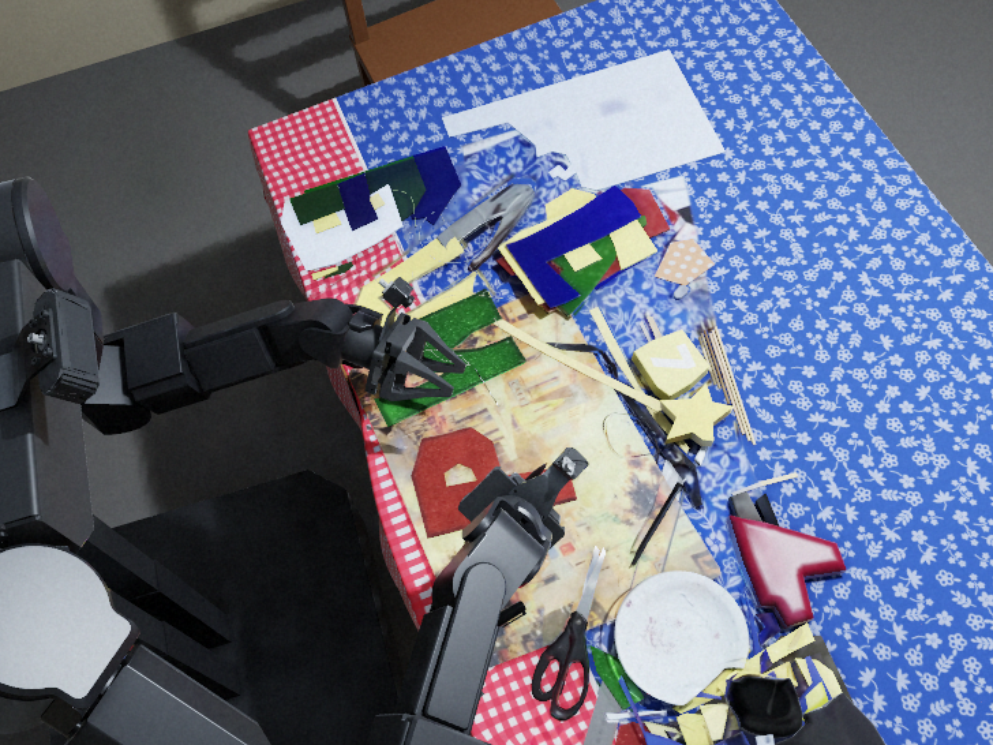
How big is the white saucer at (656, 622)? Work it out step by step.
True size: about 15.3 cm
Opposite edges: (623, 667), (733, 598)
Size in the image = sqrt((733 - 623)^2 + (667 - 598)^2) = 130 px
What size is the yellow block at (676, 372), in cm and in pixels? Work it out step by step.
True size: about 8.1 cm
Opposite edges: (655, 339), (688, 390)
Size in the image = sqrt((688 - 655)^2 + (390 - 339)^2) = 61 px
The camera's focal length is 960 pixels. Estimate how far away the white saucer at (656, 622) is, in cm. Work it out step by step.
Distance = focal length * true size / size in the image = 960 * 15.3 / 130 = 113.0 cm
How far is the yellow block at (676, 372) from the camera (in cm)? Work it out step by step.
Distance = focal length * true size / size in the image = 960 * 8.1 / 61 = 127.5 cm
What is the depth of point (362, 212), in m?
1.448
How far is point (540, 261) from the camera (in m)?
1.357
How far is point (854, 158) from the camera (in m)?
1.389
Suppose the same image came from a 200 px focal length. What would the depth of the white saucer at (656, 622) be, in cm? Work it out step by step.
Distance = focal length * true size / size in the image = 200 * 15.3 / 130 = 23.5 cm
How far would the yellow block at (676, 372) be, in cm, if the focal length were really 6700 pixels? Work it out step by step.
Distance = focal length * true size / size in the image = 6700 * 8.1 / 61 = 889.7 cm
